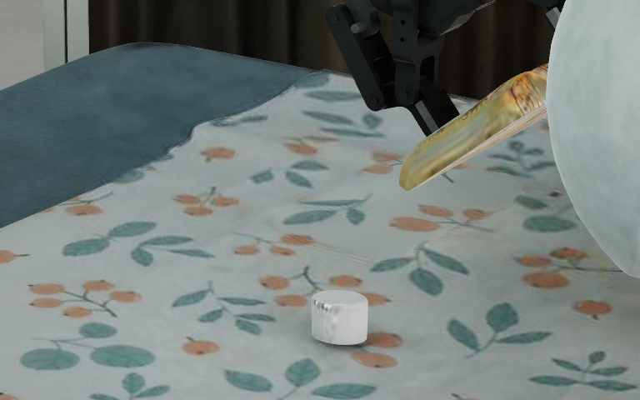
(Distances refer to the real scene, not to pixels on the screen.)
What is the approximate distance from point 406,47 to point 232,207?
13.84 inches

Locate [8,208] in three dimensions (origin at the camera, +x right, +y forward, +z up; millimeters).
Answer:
(-202, 1489, -6)

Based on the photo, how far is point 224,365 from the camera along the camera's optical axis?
49.45 inches

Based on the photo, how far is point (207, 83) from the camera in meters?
1.764

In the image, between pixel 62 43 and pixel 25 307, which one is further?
pixel 62 43

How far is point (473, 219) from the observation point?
4.872 feet

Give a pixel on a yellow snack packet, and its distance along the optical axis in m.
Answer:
(503,110), 1.079 m

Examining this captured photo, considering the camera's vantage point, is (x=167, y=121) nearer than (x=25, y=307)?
No

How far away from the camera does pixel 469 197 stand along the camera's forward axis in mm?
1525

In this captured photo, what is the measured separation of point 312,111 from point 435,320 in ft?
1.326

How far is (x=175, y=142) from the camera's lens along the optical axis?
162.5 cm

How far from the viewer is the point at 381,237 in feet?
4.759

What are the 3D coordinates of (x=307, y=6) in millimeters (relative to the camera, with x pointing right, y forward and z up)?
(-11, 1895, 160)

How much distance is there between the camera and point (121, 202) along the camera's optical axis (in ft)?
4.925

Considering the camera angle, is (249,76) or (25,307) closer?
(25,307)

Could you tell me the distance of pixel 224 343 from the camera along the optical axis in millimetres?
1284

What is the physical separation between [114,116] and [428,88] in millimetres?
533

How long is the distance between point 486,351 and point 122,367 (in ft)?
0.665
